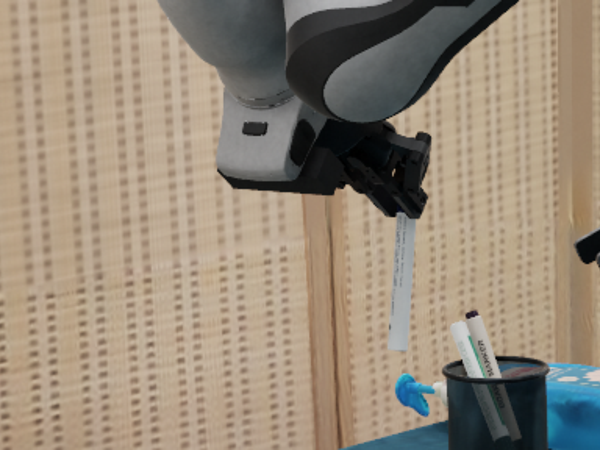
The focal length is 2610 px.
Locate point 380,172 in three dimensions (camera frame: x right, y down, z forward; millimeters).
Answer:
(61, -40, 1968)

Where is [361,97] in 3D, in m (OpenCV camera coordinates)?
(0.041, -0.085, 1.732)

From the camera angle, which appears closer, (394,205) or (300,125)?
(300,125)

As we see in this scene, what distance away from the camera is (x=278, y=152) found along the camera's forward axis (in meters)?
1.853

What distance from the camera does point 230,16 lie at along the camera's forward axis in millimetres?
1789

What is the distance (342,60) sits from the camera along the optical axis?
67.54 inches

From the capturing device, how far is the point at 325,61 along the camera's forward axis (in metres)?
1.720

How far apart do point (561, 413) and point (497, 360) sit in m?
0.085

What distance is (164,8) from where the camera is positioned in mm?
1801

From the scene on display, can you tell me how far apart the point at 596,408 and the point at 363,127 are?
43.3 cm

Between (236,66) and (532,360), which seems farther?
(532,360)

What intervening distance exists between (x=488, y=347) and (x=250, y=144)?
0.410 meters

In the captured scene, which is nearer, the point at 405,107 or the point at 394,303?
the point at 405,107

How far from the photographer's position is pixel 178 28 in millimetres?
1813

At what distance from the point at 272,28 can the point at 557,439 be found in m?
0.599

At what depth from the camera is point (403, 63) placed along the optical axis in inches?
67.78

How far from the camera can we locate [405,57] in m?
1.719
